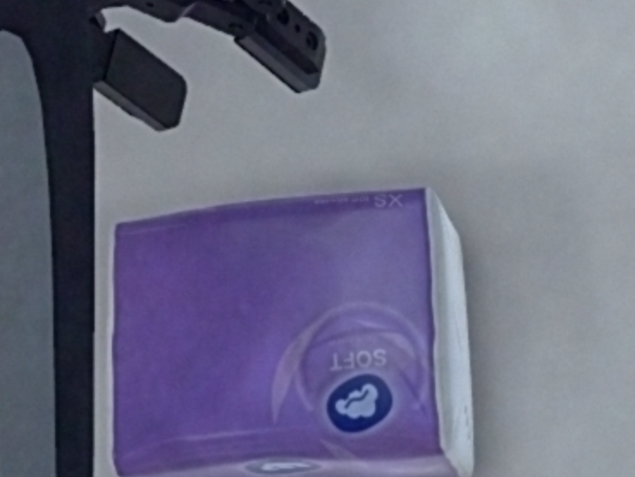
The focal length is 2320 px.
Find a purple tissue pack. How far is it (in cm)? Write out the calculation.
Pixel: (279, 303)
Opposite edges: (106, 359), (467, 331)
Size in pixels = √((467 - 106)² + (359 - 331)²) = 362 px
Actual size ≈ 13.0 cm
Depth = focal length · actual size / size in pixels = 2320 · 13.0 / 362 = 83.3 cm
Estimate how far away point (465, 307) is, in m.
0.875
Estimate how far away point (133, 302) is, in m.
0.840
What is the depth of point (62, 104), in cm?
40.7
